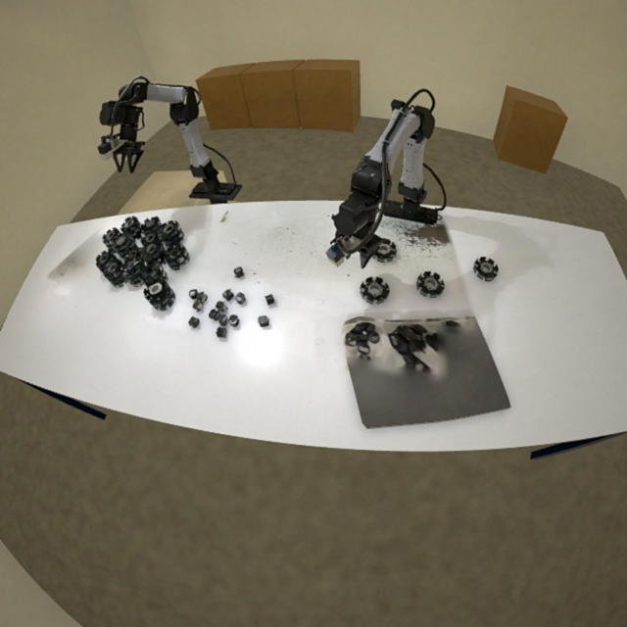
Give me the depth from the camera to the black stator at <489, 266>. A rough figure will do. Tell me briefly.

Estimated at 90 cm.

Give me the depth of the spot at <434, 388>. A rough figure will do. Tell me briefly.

Estimated at 72 cm.

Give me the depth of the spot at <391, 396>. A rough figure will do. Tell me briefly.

Estimated at 72 cm.

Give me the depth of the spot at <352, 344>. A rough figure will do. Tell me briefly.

Estimated at 80 cm.

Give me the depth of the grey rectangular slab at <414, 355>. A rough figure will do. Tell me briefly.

Estimated at 77 cm.

